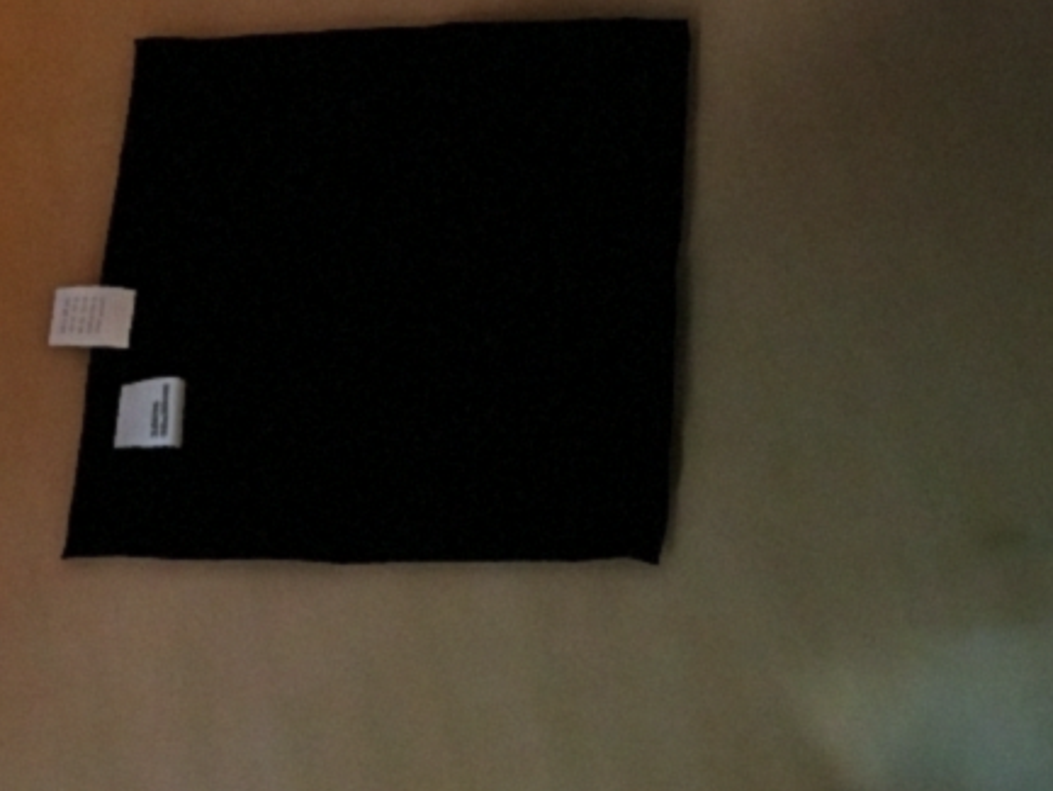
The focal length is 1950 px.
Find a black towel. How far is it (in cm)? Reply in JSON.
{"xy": [278, 261], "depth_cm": 105.8}
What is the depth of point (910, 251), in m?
0.99
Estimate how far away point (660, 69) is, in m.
1.06
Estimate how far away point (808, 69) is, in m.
1.04
